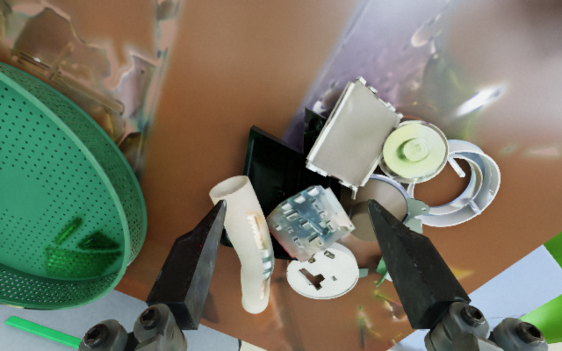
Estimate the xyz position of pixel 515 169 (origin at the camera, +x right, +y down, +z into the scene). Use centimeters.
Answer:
(21.6, -0.5, 20.8)

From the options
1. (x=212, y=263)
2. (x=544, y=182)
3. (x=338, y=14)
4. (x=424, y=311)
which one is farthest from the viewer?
(x=544, y=182)

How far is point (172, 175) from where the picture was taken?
0.746 ft

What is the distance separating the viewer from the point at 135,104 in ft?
0.655

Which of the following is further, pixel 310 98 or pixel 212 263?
pixel 310 98

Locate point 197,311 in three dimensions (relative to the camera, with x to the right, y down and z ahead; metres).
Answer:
(-0.031, 0.050, 0.083)

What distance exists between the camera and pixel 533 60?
17.1cm

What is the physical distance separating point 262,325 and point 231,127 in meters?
0.284

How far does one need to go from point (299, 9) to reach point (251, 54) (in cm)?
4.7

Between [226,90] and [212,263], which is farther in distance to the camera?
[226,90]

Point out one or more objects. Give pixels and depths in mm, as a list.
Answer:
- rectangular panel (359,129): 177 mm
- beige bent pipe (251,217): 170 mm
- green round disc (421,162): 180 mm
- blue circuit board (311,222): 195 mm

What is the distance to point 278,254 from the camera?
0.749 feet

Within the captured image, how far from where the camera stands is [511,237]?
239mm

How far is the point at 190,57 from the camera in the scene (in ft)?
0.595

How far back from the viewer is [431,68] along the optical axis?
176 millimetres

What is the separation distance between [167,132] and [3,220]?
0.772 feet

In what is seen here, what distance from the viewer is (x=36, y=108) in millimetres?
201

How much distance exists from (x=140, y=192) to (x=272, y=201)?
0.457ft
